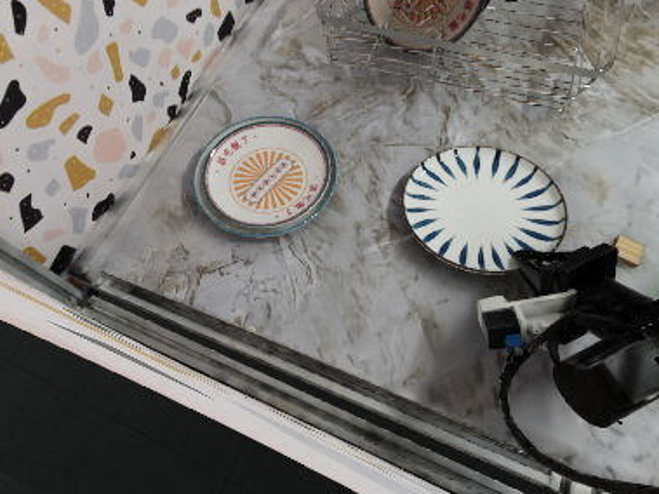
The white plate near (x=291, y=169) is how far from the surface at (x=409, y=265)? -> It's about 21.5cm.
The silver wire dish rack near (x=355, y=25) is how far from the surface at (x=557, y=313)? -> It's about 45.4cm.
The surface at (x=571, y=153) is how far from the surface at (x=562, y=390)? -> It's about 38.1cm.
